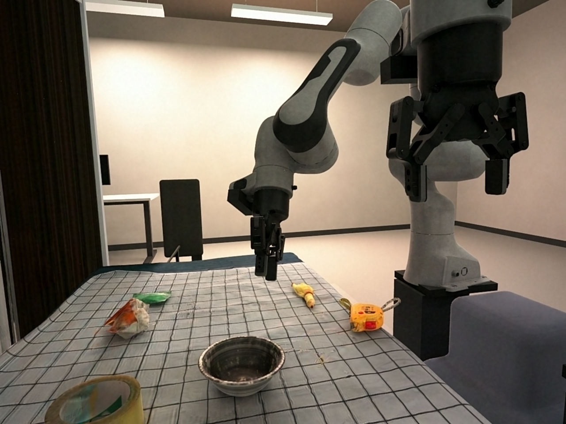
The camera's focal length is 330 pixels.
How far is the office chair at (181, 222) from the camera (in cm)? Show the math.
True span ≈ 44.4 cm
Edge pixels: (179, 179), (183, 256)
Apparent span = √((183 − 179)² + (256 − 179)²) = 77 px
Distance from the camera = focal length × true span ÷ apparent span = 330 × 44.4 ÷ 77 = 190.3 cm
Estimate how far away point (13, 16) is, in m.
1.087
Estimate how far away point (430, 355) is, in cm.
87.2
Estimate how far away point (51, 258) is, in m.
1.222
